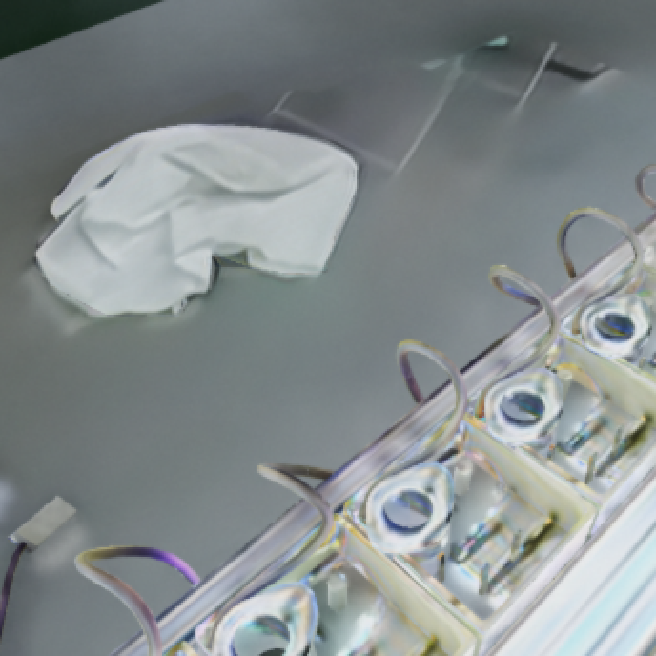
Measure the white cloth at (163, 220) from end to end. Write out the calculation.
Real span ~ 20.2 cm
Edges: (55, 220), (342, 220)
Apparent span = 342 - 55 = 287 px
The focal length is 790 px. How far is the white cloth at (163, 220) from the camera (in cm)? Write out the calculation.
Depth = focal length * real span / apparent span = 790 * 20.2 / 287 = 55.6 cm
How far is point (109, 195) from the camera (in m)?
0.546
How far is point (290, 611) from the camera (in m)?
0.190
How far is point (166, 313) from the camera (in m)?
0.486
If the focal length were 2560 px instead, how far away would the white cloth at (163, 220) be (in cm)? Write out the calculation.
Depth = focal length * real span / apparent span = 2560 * 20.2 / 287 = 180.2 cm
